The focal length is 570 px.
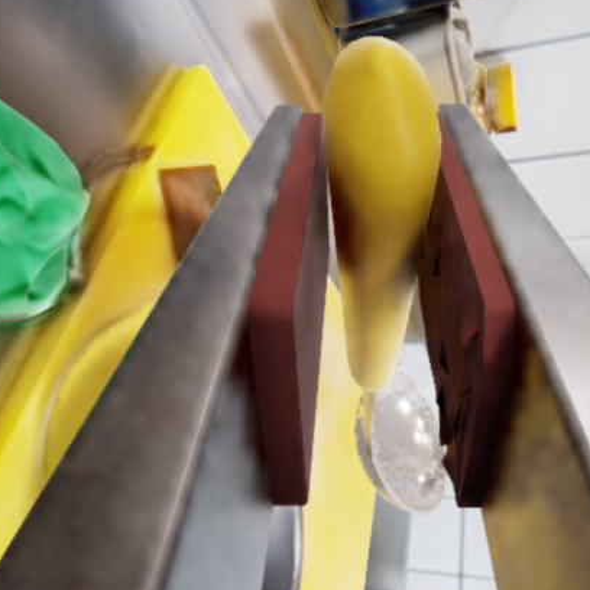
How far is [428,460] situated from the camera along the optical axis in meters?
0.321

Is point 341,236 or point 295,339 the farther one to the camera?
point 341,236

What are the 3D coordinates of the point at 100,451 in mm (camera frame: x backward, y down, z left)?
(-28, 7, 9)

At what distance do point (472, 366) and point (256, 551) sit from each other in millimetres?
20

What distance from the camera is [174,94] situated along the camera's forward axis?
47.5cm

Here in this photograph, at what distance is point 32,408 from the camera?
32.9 cm

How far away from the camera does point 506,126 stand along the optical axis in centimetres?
52.0

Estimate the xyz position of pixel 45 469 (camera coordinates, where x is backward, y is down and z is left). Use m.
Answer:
(-0.336, 0.094, 0.135)

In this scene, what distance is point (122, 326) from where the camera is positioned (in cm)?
39.2

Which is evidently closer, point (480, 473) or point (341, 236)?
point (480, 473)

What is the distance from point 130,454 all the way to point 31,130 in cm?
34.3

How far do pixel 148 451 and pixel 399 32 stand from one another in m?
0.454

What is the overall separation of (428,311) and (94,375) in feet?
1.106

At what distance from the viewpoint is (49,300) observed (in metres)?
0.350

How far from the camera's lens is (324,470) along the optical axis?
678 mm

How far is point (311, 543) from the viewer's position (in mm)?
638

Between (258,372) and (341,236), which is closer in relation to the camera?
(258,372)

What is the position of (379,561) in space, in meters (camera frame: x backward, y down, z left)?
(-1.140, 0.516, -0.168)

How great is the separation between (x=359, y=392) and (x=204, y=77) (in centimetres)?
47.6

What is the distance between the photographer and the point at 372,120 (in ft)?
0.151
